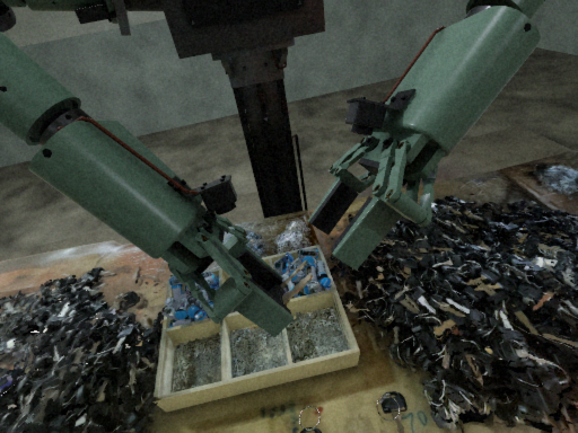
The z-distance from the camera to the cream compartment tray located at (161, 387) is three hundred eighty-six millimetres.
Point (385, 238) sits five hundred thirty-eight millimetres from the camera.
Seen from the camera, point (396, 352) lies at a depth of three hundred ninety-six millimetres.
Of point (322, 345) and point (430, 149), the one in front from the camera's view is point (430, 149).
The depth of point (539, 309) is three hundred seventy-nine millimetres.
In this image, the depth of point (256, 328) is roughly four hundred fifty-four millimetres.
